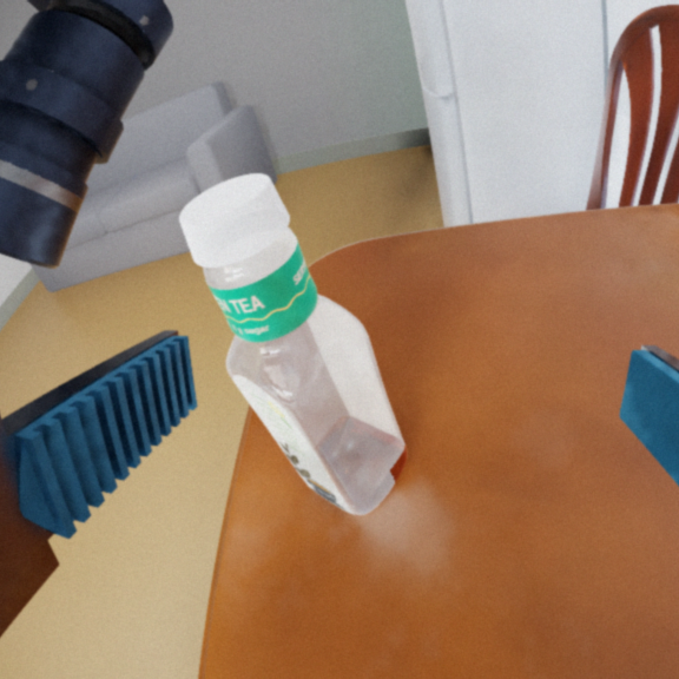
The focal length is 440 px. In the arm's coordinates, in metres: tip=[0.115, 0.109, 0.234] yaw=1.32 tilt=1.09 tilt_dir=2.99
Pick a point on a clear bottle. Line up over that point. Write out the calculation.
Clear bottle: at (298, 347)
Where the gripper would land: (465, 595)
Gap right in the image ≈ -0.059 m
Gap up in the image ≈ 0.069 m
Image right, in the arm's axes = (cos(yaw), sin(yaw)) = (cos(1.32), sin(1.32)) = (0.248, 0.969)
Image up, in the arm's axes = (-sin(yaw), cos(yaw)) = (-0.969, 0.248)
Move = gap right × image right + gap up × image up = -0.059 × (0.248, 0.969) + 0.069 × (-0.969, 0.248) = (-0.081, -0.040) m
New position = tip + move = (0.115, 0.109) + (-0.081, -0.040) = (0.034, 0.069) m
Distance to move = √((-0.081)² + (-0.040)²) = 0.090 m
Already lined up (within 0.02 m)? 0.090 ≥ 0.02, so no
